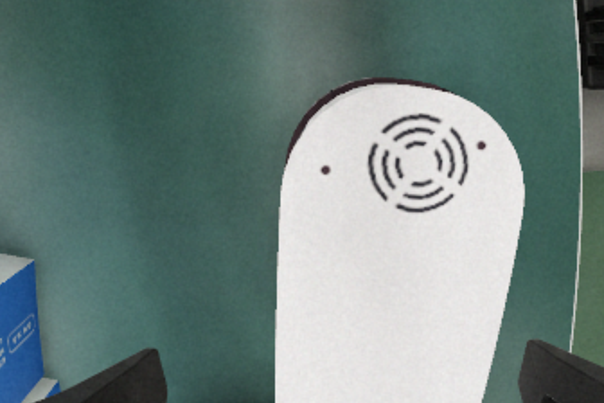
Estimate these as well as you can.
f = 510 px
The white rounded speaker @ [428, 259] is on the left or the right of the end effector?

right

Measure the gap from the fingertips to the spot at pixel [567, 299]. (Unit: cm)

20.1 centimetres

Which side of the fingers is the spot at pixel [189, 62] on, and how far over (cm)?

left 6.9 centimetres

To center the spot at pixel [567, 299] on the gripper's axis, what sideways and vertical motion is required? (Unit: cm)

right 13.3 centimetres and down 6.8 centimetres

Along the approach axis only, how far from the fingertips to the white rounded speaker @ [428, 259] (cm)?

5.0 centimetres

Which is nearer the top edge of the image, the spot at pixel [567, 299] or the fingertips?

the spot at pixel [567, 299]

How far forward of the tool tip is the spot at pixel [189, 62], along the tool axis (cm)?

14.8 centimetres

